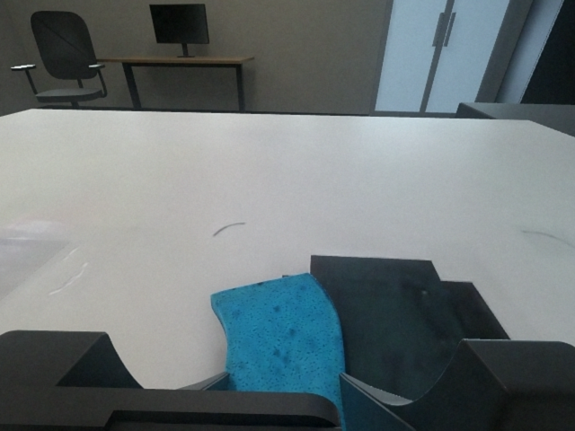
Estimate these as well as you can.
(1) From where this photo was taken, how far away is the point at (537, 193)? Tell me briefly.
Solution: The point at (537, 193) is at a depth of 0.357 m.
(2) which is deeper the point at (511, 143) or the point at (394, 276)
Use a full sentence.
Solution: Measured from the camera, the farther of the point at (511, 143) and the point at (394, 276) is the point at (511, 143).
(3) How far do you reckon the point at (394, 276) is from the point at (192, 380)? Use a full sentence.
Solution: The point at (394, 276) and the point at (192, 380) sit about 0.164 m from each other.
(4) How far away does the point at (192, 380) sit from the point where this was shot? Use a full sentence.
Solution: The distance from the camera to the point at (192, 380) is 0.158 m.
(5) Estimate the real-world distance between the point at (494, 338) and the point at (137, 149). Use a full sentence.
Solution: Taking depth into account, the point at (494, 338) and the point at (137, 149) are 0.534 m apart.
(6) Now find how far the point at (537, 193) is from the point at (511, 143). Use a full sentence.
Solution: Measured in 3D, the distance from the point at (511, 143) to the point at (537, 193) is 0.229 m.
